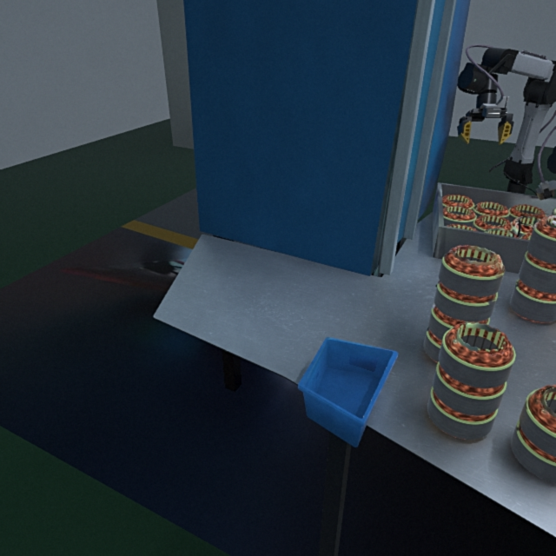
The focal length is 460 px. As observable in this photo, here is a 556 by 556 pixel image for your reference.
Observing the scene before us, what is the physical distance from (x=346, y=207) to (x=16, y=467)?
138.7 centimetres

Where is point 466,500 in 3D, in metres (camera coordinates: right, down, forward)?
(0.593, 0.703, 1.462)

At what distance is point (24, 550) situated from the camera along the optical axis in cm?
132.9

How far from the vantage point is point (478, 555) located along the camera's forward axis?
4.323 feet

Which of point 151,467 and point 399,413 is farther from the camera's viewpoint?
point 151,467

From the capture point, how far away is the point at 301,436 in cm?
167.6

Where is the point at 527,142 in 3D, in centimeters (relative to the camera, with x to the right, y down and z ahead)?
(84.6, -46.1, 157.1)

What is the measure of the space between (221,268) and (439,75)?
0.780 m

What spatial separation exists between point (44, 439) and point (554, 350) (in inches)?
64.47

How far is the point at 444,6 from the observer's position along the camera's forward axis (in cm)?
115.0

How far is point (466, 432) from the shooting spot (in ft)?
2.577

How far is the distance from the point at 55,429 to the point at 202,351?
65.3 cm

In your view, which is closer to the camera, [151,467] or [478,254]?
[478,254]

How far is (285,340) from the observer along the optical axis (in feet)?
3.409

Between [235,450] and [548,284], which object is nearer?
[548,284]

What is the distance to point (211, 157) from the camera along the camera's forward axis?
136.5cm

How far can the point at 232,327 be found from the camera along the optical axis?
1077 millimetres
